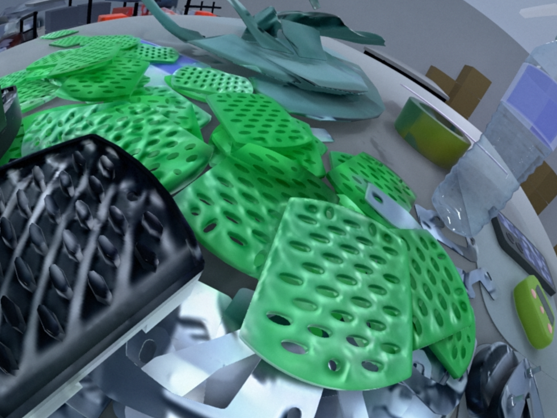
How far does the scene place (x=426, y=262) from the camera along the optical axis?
0.361 feet

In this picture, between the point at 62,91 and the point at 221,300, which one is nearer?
the point at 221,300

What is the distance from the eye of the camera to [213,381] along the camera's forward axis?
6.5cm

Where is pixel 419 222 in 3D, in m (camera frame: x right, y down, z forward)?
(0.109, 0.010, 0.174)

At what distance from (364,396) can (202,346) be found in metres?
0.063

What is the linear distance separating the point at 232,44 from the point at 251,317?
0.320 meters

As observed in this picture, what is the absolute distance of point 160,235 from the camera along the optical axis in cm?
6.3

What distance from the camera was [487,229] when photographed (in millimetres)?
219

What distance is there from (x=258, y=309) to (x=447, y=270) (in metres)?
0.104

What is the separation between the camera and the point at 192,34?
0.818 feet

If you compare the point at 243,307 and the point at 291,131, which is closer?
the point at 243,307

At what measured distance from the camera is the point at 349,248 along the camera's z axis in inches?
4.03

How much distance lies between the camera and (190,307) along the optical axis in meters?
0.085

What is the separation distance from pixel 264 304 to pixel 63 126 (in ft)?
0.471

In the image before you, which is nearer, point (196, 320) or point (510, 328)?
point (196, 320)

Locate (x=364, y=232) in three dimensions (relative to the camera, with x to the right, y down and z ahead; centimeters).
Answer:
(3.8, 1.1, 10.8)

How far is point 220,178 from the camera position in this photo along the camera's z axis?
0.112 metres
